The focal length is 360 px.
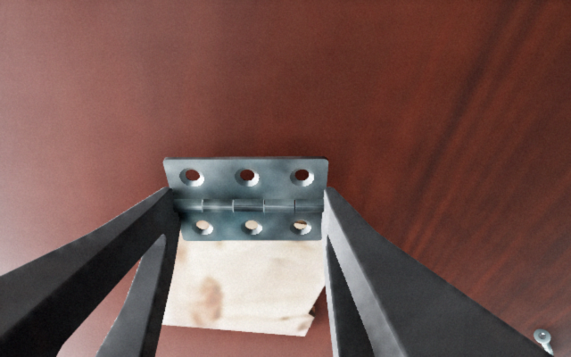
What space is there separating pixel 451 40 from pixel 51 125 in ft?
0.41

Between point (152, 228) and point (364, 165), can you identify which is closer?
point (152, 228)

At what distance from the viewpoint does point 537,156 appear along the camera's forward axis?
129 millimetres

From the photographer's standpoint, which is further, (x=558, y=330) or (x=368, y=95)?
(x=558, y=330)

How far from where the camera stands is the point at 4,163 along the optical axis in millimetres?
128

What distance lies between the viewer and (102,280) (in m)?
0.07

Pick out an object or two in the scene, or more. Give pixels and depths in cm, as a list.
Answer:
- metal hinge (223, 195): 10.9 cm
- silver screw (540, 334): 19.8 cm

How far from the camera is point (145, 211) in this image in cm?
8.9

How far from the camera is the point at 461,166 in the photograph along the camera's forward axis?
132mm

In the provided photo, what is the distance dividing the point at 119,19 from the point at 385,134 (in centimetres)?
8.7

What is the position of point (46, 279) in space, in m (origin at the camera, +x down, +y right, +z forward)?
(0.017, -0.039, 0.059)

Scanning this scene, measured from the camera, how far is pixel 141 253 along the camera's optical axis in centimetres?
8.6

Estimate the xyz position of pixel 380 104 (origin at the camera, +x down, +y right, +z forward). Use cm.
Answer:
(-2.3, 3.0, 11.6)

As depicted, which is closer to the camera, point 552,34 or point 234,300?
point 552,34

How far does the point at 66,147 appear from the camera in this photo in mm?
124

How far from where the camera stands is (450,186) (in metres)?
0.14

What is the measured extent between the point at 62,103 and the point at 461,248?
16.3cm

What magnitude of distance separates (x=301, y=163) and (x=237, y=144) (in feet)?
0.10
